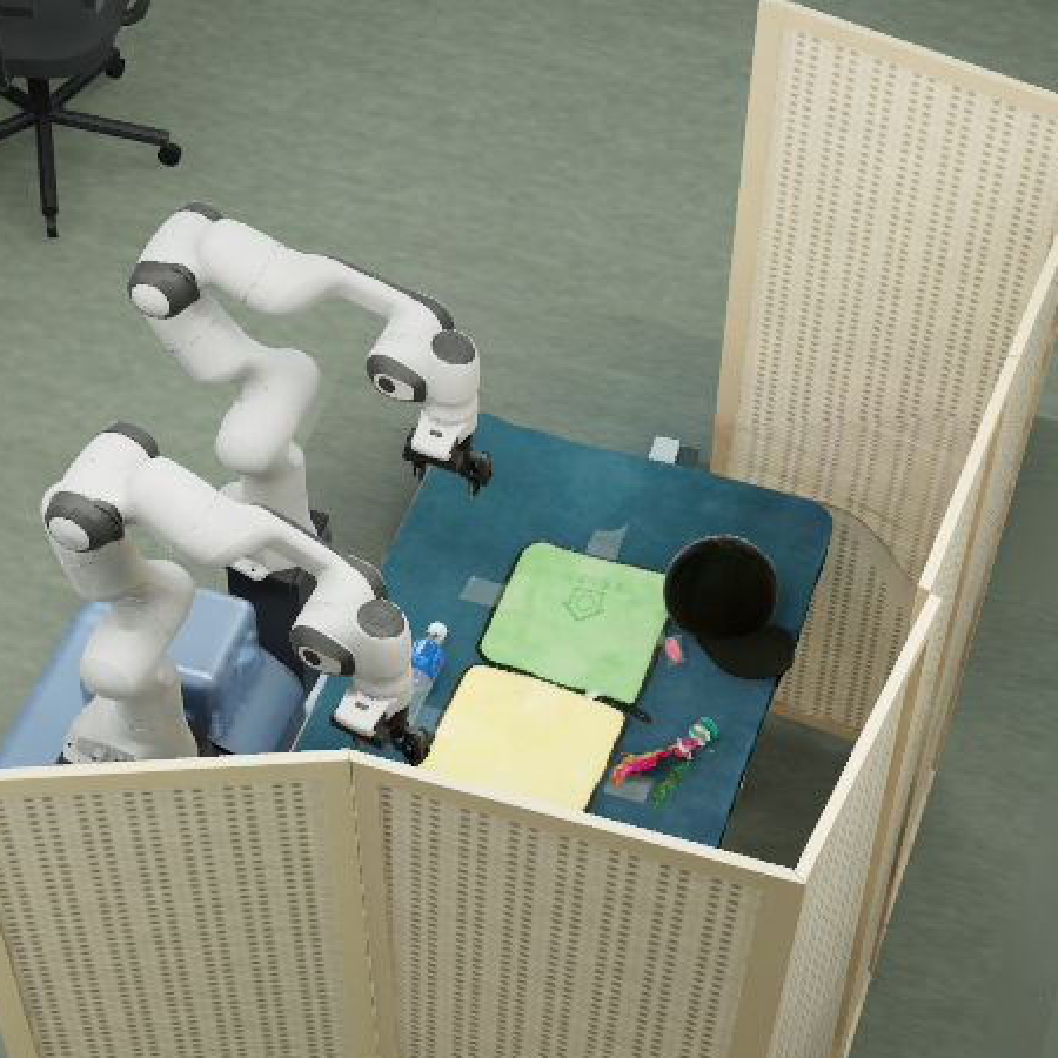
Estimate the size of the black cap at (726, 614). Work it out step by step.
Real size ~ 24.7 cm
Edges: (706, 538), (744, 679)
Apparent size = sqrt((744 - 706)**2 + (679 - 538)**2) = 146 px
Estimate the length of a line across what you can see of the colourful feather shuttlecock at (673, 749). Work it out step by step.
Real size ~ 19.1 cm
Edges: (616, 779), (716, 727)
Apparent size = sqrt((716 - 616)**2 + (779 - 727)**2) = 113 px
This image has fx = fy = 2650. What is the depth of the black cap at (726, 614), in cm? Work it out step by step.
Distance = focal length * real size / apparent size = 2650 * 24.7 / 146 = 448.3 cm
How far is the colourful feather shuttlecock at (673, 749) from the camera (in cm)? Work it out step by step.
Distance = focal length * real size / apparent size = 2650 * 19.1 / 113 = 447.9 cm
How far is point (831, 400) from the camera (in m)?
4.569
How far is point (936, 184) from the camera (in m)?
4.107
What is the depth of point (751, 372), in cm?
462.1
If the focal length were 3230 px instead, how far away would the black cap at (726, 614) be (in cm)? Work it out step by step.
Distance = focal length * real size / apparent size = 3230 * 24.7 / 146 = 546.4 cm
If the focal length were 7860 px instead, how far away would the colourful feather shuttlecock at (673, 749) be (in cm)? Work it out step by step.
Distance = focal length * real size / apparent size = 7860 * 19.1 / 113 = 1328.5 cm
